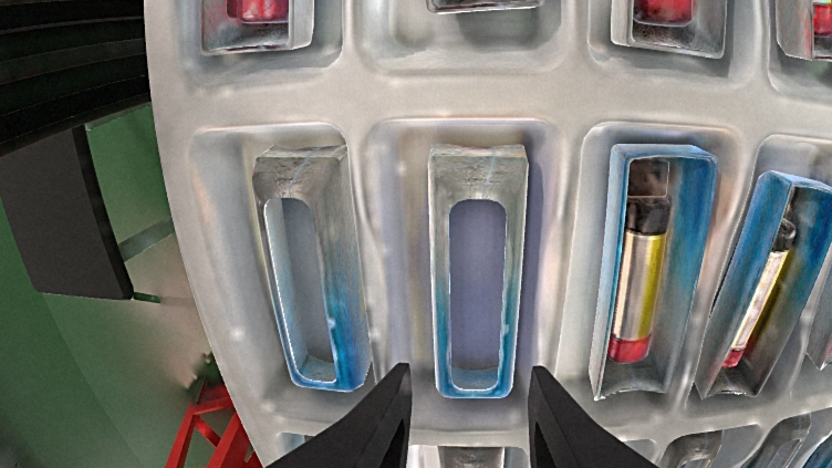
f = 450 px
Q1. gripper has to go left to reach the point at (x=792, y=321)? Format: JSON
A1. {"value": false}

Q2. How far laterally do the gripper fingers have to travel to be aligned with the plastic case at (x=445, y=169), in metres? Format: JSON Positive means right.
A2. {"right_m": -0.006}

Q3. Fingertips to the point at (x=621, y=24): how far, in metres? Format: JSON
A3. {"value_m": 0.097}

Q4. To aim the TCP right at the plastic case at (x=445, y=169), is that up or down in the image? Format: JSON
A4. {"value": "up"}

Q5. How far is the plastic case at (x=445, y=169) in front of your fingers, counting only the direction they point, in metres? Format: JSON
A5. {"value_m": 0.016}

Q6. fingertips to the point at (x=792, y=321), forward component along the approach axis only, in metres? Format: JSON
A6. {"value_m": 0.012}

